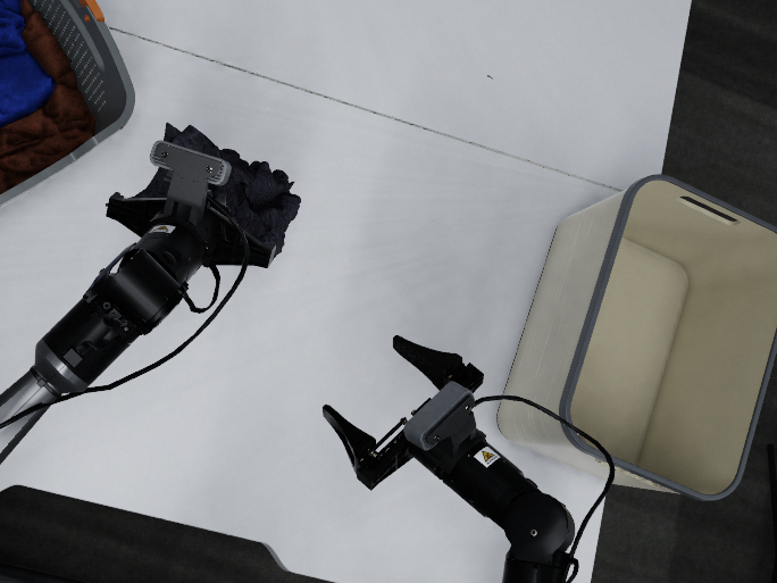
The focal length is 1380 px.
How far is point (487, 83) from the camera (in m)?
1.872
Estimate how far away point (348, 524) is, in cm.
173.3
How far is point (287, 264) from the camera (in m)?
1.760
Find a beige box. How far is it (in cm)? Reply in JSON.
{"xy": [685, 327], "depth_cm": 187.2}
